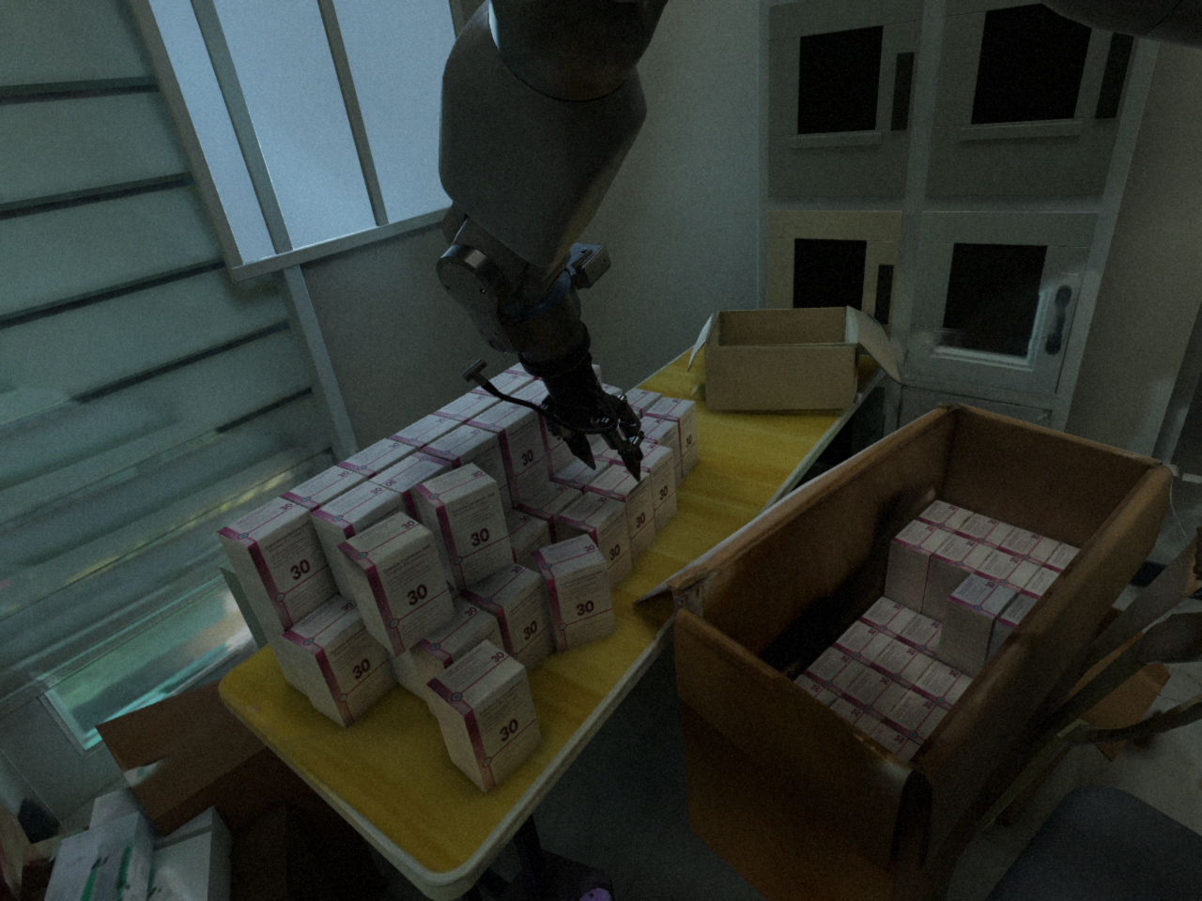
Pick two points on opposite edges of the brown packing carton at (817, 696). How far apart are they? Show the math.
Physical span ≈ 62.4 cm
Edge pixels: (715, 853), (1003, 415)
Span in the image = √((1003 − 715)² + (853 − 415)²) = 524 px
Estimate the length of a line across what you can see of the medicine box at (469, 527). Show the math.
Physical span ≈ 10.5 cm
Edge pixels: (447, 473), (489, 575)
Span in the image = √((489 − 447)² + (575 − 473)²) = 110 px
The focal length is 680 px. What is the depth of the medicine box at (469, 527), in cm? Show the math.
Depth = focal length × physical span ÷ span in the image = 680 × 10.5 ÷ 110 = 64.9 cm
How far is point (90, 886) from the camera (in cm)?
74.3
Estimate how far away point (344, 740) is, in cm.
61.2
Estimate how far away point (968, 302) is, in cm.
111.4
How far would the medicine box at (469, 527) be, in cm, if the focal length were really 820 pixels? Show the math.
Depth = focal length × physical span ÷ span in the image = 820 × 10.5 ÷ 110 = 78.3 cm
